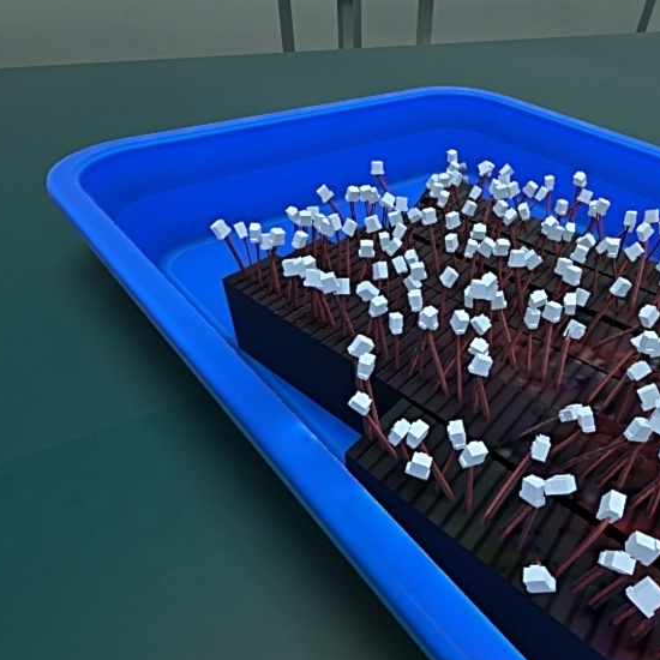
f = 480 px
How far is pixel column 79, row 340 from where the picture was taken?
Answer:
About 8.4 inches
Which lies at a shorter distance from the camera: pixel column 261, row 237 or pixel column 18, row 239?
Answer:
Pixel column 261, row 237
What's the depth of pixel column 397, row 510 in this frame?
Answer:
About 4.2 inches
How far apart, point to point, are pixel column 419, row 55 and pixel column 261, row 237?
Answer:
About 22.6 inches
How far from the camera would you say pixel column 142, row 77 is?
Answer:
About 21.1 inches
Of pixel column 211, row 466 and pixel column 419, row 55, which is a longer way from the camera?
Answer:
Pixel column 419, row 55
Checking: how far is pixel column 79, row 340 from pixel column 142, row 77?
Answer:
About 15.8 inches
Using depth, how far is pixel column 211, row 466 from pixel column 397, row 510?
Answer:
About 2.8 inches
